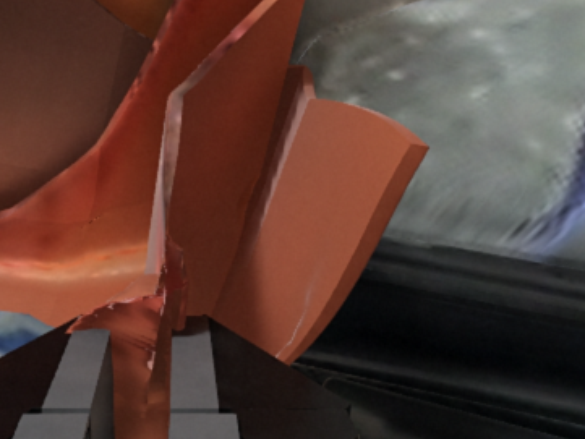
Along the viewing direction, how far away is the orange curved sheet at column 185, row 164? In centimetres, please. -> 15.5 centimetres
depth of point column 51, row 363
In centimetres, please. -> 10.5 centimetres
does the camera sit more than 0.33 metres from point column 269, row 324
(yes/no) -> no
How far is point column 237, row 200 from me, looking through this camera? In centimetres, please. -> 19.8 centimetres
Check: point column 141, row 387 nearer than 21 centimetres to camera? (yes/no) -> yes
